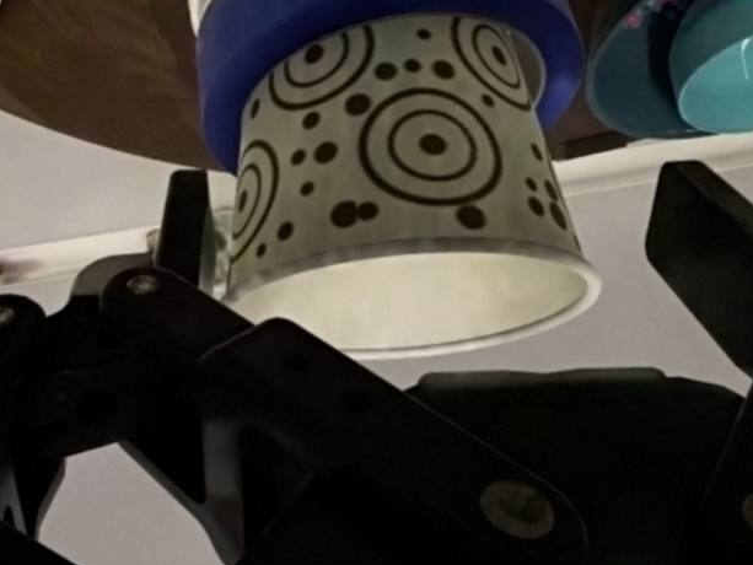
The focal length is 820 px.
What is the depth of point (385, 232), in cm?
15.5
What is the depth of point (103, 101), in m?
0.484
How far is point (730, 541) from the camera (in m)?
0.069
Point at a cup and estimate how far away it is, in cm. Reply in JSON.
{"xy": [419, 163], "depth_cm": 16.2}
